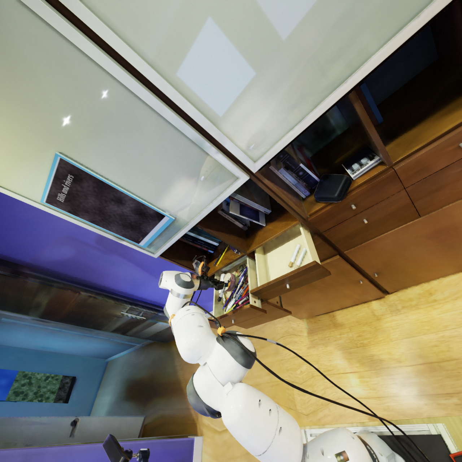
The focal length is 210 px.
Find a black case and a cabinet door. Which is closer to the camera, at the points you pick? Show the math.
Black case: pixel (328, 190), depth ≈ 84.0 cm
Cabinet door: pixel (381, 256), depth ≈ 111.9 cm
Compare the depths: 84.0 < 111.9
Answer: black case
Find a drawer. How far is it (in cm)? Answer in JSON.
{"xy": [382, 187], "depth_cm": 79.2}
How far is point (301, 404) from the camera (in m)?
1.560
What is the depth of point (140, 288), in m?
2.264
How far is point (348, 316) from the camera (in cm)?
159.7
